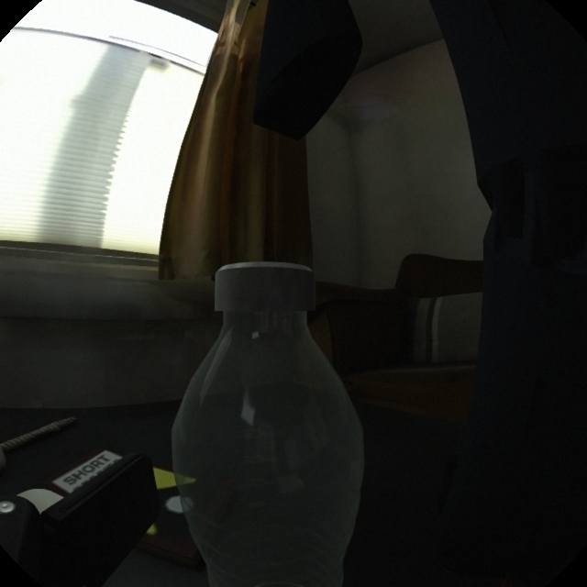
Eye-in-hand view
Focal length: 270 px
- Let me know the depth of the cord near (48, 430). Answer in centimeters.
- 22.3 centimeters
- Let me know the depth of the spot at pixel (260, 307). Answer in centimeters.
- 6.5 centimeters
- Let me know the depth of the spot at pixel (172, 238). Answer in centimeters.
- 72.3 centimeters
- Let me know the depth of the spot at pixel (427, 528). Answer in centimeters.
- 13.8 centimeters
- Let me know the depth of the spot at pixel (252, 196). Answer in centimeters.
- 74.1 centimeters
